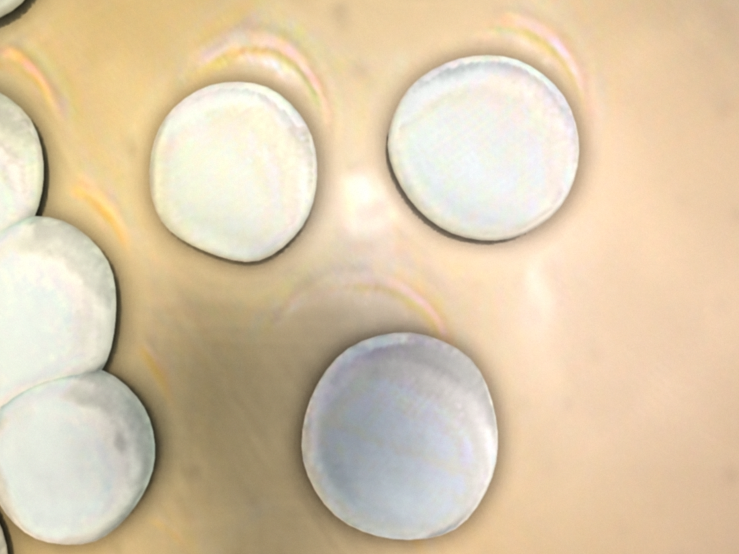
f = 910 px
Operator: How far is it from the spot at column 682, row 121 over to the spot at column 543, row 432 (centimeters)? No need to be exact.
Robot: 5
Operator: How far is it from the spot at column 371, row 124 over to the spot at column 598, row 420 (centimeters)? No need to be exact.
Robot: 5
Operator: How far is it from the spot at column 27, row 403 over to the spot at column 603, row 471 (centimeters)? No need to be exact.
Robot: 8
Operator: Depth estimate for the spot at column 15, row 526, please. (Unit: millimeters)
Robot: 134
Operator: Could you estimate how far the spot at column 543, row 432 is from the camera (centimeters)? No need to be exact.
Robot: 13
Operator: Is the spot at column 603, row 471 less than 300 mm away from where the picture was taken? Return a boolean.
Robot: true
